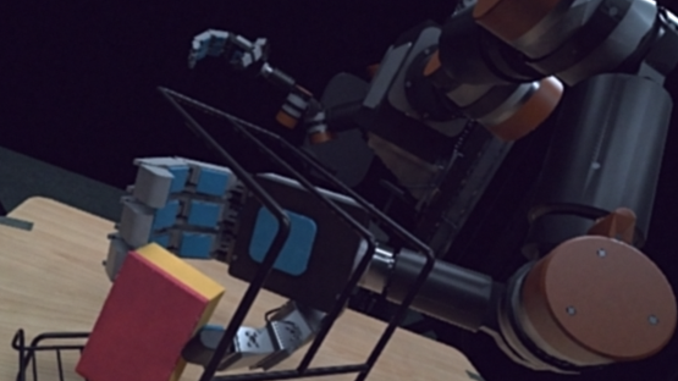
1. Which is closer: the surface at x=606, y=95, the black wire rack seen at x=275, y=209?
The black wire rack seen at x=275, y=209
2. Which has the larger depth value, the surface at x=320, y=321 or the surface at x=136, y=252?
The surface at x=320, y=321
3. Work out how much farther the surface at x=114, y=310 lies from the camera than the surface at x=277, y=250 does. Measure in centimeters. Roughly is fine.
15 centimeters
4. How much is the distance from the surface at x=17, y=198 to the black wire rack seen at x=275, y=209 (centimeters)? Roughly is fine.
202 centimeters
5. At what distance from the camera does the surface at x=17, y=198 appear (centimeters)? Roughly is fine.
169 centimeters
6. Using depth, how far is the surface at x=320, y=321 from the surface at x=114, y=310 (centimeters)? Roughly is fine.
18 centimeters
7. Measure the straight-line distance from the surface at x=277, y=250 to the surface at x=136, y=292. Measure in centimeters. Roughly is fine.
19 centimeters
